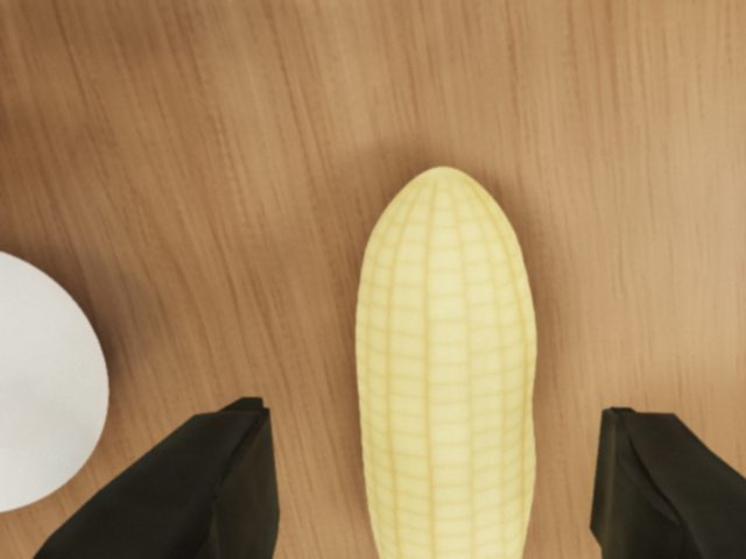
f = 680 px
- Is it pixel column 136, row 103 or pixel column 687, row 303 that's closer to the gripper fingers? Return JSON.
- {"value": "pixel column 687, row 303"}
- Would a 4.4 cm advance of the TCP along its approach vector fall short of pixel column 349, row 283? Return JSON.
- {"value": false}
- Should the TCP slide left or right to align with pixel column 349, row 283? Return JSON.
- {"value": "left"}
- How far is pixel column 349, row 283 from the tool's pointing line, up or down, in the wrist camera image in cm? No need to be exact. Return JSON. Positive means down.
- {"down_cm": -2}
